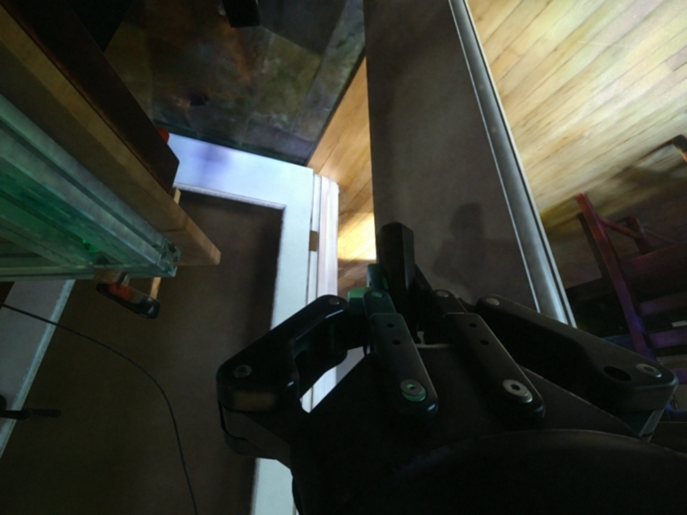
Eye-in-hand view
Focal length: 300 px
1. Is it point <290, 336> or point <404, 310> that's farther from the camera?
Point <404, 310>
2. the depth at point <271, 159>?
About 119.0 cm
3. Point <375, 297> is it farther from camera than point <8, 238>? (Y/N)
N
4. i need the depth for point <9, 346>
About 69.9 cm
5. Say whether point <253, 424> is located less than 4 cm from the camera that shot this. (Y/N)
N
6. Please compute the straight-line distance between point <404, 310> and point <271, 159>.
About 117.1 cm
